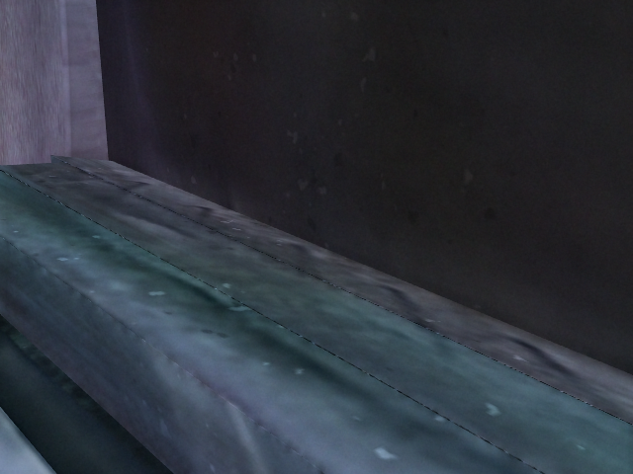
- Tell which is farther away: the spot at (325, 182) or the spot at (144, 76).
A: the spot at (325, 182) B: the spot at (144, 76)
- B
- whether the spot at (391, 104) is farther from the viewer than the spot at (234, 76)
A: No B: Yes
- A
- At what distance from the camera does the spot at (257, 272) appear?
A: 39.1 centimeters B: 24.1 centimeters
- A
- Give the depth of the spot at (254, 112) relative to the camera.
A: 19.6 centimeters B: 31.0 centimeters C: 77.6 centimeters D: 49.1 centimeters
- D
